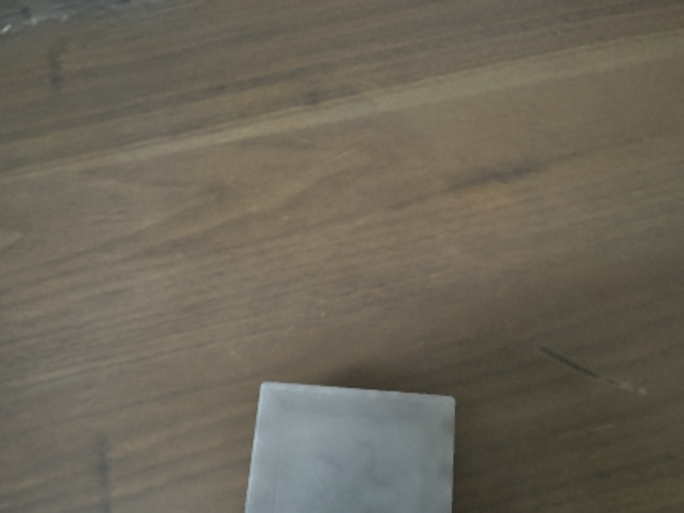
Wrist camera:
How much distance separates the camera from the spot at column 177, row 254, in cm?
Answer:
Roughly 26.7 centimetres.
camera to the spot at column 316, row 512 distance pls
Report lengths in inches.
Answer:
Roughly 7.3 inches.
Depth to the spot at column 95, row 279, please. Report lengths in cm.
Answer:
Roughly 26.4 centimetres.
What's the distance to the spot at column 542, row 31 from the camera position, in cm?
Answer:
Roughly 30.0 centimetres.
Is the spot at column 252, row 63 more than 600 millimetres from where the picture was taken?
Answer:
No.
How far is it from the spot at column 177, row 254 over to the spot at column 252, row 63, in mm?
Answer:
Roughly 85 millimetres.
